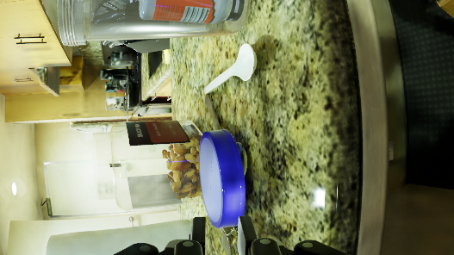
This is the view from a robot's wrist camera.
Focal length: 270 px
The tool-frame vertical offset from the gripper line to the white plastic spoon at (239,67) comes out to 118 millimetres up.
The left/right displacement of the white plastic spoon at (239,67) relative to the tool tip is 26 millimetres to the right.
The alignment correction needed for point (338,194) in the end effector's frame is 84 millimetres to the right and 15 millimetres up.
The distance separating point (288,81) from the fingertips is 133 millimetres.
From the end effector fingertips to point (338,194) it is 87 millimetres.
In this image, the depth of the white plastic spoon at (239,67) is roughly 290 millimetres.
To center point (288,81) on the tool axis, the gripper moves 59 millimetres to the right and 97 millimetres up.
